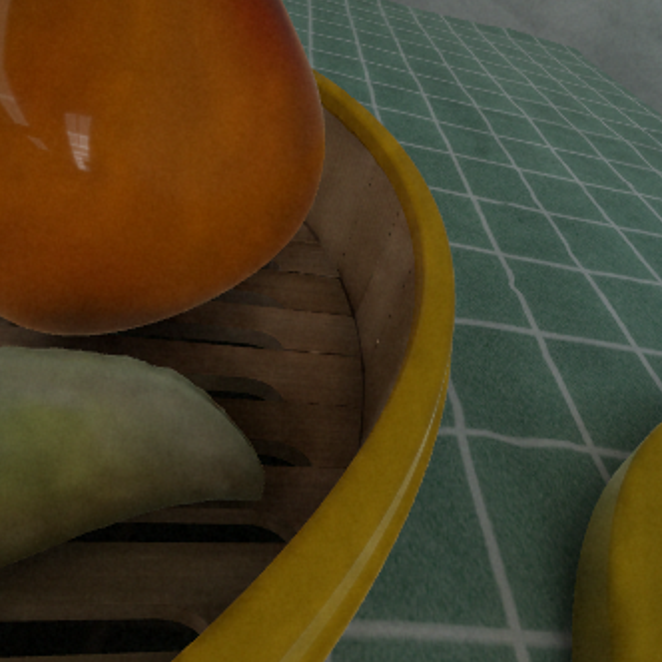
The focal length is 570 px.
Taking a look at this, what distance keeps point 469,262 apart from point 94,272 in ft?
0.530

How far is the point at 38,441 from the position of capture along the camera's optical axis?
7.4 cm

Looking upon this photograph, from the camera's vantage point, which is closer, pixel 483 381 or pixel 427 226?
pixel 427 226

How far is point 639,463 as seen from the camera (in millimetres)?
138

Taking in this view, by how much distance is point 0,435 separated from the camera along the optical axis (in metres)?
0.071

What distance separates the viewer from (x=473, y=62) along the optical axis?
0.472 m

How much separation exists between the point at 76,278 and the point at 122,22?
0.125 ft

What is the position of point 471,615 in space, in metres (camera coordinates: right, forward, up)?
(0.028, 0.121, -0.055)

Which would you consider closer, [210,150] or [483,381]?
[210,150]

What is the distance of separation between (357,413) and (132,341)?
0.047 metres

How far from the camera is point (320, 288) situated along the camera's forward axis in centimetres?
14.1

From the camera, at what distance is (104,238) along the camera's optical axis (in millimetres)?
82

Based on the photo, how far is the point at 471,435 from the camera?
154 millimetres

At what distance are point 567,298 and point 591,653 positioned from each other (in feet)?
0.440

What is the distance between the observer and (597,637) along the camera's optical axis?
0.367 ft

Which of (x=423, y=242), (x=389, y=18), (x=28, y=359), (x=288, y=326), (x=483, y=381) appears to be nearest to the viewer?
(x=28, y=359)

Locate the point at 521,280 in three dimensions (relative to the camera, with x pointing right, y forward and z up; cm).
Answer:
(7.4, 21.9, 2.1)
